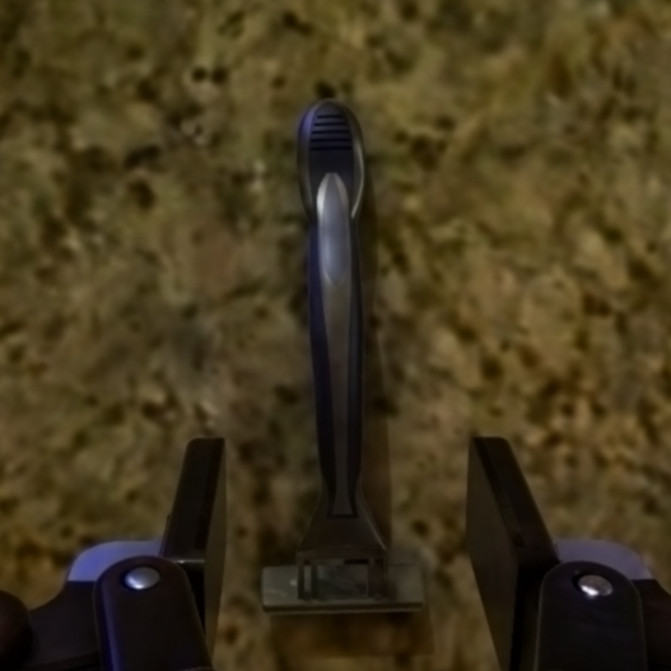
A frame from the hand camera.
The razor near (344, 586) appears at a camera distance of 0.23 m.
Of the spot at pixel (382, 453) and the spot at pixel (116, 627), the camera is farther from the spot at pixel (382, 453).
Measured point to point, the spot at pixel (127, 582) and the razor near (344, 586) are 0.12 m apart.
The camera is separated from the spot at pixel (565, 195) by 0.24 m.
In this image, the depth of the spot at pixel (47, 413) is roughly 0.24 m.
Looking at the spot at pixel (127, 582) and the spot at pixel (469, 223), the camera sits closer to the spot at pixel (127, 582).
